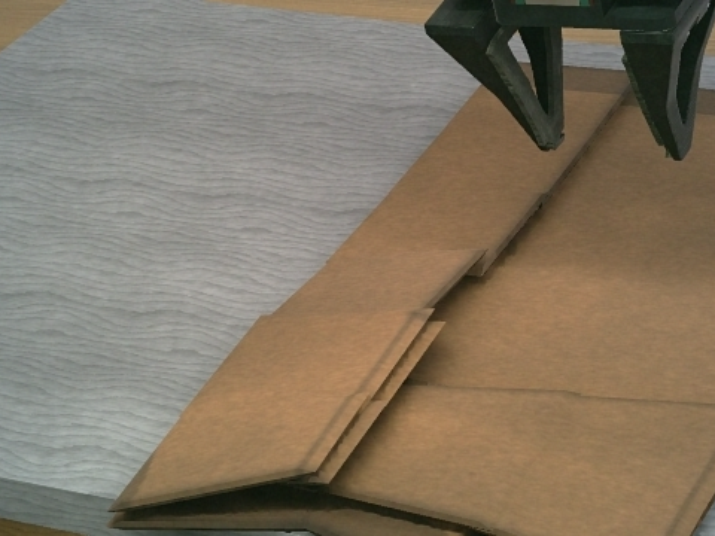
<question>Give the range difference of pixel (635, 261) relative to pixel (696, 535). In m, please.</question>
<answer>0.174 m</answer>
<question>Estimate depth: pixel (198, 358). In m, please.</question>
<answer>1.146 m</answer>
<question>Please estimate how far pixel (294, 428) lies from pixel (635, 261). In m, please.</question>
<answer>0.204 m</answer>
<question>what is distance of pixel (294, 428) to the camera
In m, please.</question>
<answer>1.044 m</answer>
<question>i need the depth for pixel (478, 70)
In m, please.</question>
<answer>1.050 m</answer>
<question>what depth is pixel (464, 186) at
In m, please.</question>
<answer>1.242 m</answer>
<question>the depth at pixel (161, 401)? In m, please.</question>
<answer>1.118 m</answer>
